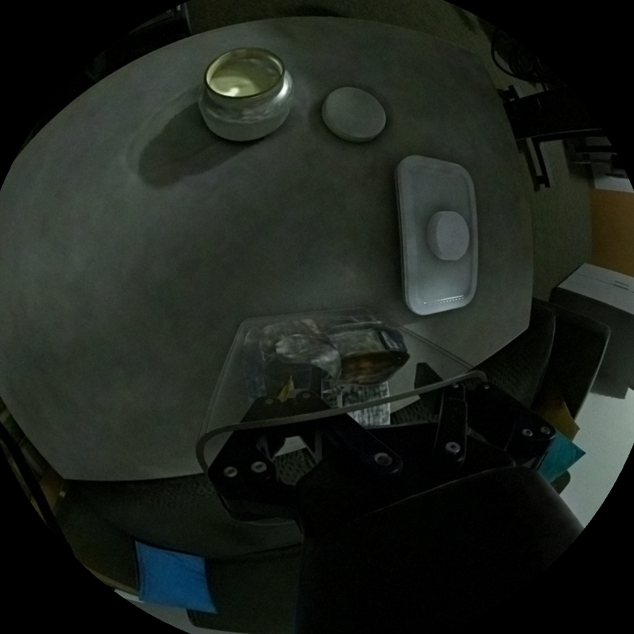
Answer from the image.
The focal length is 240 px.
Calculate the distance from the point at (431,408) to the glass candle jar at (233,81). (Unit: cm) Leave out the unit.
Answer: 27.5
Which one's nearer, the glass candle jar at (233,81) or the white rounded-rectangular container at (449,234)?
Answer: glass candle jar
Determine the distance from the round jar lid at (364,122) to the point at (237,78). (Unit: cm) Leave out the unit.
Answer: 12.3
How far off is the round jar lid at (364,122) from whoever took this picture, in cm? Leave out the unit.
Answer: 16.8
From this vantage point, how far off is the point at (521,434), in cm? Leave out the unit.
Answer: 6.1
